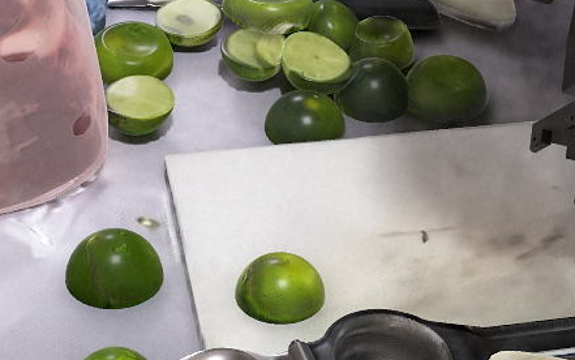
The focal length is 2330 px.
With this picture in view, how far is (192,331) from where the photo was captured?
1.19 m

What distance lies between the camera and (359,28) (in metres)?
1.37

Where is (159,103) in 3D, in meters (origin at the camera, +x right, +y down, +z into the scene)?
(-0.071, -0.043, 1.302)

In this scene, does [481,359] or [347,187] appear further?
[347,187]

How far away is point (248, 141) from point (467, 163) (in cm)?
12.5

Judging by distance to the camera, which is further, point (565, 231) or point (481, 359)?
point (565, 231)

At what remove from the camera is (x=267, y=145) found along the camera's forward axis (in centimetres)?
131.0

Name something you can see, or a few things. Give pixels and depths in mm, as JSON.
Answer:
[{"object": "halved lime", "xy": [141, 94], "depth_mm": 1308}]

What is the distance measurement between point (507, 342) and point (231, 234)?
0.17m

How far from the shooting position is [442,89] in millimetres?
1327

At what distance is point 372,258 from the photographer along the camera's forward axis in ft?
4.00

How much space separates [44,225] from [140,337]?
0.10 m

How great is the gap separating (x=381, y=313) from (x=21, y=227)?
221 millimetres

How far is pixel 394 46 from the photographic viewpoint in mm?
1359

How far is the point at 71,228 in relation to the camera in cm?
125.1

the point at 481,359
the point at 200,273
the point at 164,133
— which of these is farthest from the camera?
the point at 164,133

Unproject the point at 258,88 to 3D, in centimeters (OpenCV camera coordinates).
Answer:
(-1.7, -5.3, 135.2)

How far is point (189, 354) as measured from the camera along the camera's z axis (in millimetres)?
1176
